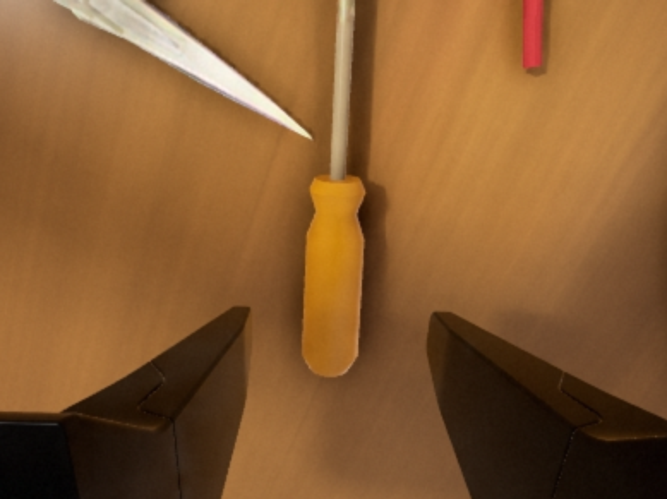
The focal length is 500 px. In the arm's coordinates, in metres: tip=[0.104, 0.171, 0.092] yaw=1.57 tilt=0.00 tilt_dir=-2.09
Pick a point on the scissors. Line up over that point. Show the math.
Scissors: at (192, 52)
Going straight down, the gripper lands at: (334, 292)
Offset right in the picture ≈ -0.037 m
Offset up in the picture ≈ 0.058 m
Picture right, in the arm's axes = (cos(yaw), sin(yaw)) = (cos(1.57), sin(1.57)) = (0.001, 1.000)
Picture up, in the arm's axes = (-sin(yaw), cos(yaw)) = (-1.000, 0.001)
Move = offset right × picture right + offset up × picture up = -0.037 × (0.001, 1.000) + 0.058 × (-1.000, 0.001) = (-0.058, -0.037) m
Target = tip + move = (0.104, 0.171) + (-0.058, -0.037) = (0.046, 0.134) m
Distance to move = √((-0.058)² + (-0.037)²) = 0.069 m
Lined up already (within 0.02 m)? 0.069 ≥ 0.02, so no
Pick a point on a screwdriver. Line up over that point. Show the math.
Screwdriver: at (326, 342)
Going straight down, the gripper lands at: (334, 292)
Offset right in the picture ≈ -0.002 m
Offset up in the picture ≈ -0.015 m
Picture right, in the arm's axes = (cos(yaw), sin(yaw)) = (cos(1.57), sin(1.57)) = (0.001, 1.000)
Picture up, in the arm's axes = (-sin(yaw), cos(yaw)) = (-1.000, 0.001)
Move = offset right × picture right + offset up × picture up = -0.002 × (0.001, 1.000) + (-0.015) × (-1.000, 0.001) = (0.015, -0.002) m
Target = tip + move = (0.104, 0.171) + (0.015, -0.002) = (0.119, 0.169) m
Distance to move = √(0.015² + (-0.002)²) = 0.015 m
Lined up already (within 0.02 m)? 0.015 < 0.02, so yes
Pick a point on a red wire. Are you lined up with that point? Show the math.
Red wire: at (528, 23)
Going straight down, the gripper lands at: (334, 292)
Offset right in the picture ≈ 0.043 m
Offset up in the picture ≈ 0.066 m
Picture right, in the arm's axes = (cos(yaw), sin(yaw)) = (cos(1.57), sin(1.57)) = (0.001, 1.000)
Picture up, in the arm's axes = (-sin(yaw), cos(yaw)) = (-1.000, 0.001)
Move = offset right × picture right + offset up × picture up = 0.043 × (0.001, 1.000) + 0.066 × (-1.000, 0.001) = (-0.066, 0.043) m
Target = tip + move = (0.104, 0.171) + (-0.066, 0.043) = (0.038, 0.214) m
Distance to move = √((-0.066)² + 0.043²) = 0.079 m
Lined up (within 0.02 m)? 0.079 ≥ 0.02, so no
